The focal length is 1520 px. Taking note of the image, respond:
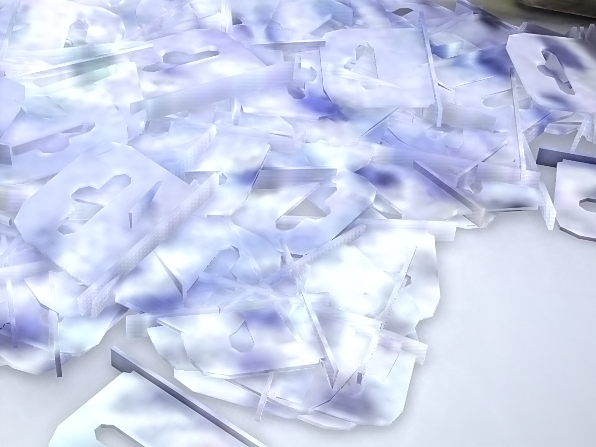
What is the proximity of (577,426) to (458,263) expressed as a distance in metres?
0.063

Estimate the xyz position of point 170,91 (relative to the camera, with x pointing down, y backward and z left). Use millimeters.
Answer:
(-37, -423, 36)

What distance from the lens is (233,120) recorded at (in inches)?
17.00

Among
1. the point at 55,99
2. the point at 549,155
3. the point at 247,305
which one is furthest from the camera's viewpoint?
the point at 549,155

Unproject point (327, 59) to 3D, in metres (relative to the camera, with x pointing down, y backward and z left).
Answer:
(-0.049, -0.455, -0.009)

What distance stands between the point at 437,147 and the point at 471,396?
90 millimetres

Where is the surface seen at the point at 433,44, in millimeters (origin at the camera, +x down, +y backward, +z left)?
(-57, -479, -43)

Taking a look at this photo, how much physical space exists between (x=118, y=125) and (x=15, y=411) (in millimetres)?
88

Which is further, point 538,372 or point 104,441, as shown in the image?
point 538,372

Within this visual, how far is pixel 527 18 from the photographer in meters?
0.516

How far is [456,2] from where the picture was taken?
520 mm

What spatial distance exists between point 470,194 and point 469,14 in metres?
0.093

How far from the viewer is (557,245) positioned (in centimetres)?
42.4

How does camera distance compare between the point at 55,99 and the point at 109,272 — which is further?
the point at 55,99

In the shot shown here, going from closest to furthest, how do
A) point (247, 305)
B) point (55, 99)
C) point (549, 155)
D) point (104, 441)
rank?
point (104, 441) → point (247, 305) → point (55, 99) → point (549, 155)

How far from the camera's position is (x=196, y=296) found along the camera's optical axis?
15.02 inches

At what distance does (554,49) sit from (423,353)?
13.8 cm

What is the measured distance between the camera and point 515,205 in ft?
1.391

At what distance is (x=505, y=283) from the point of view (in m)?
0.409

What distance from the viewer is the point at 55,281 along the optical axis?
1.244ft

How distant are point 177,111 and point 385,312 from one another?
0.282 ft

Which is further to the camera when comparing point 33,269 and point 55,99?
point 55,99

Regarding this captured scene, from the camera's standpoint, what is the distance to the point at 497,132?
442 millimetres
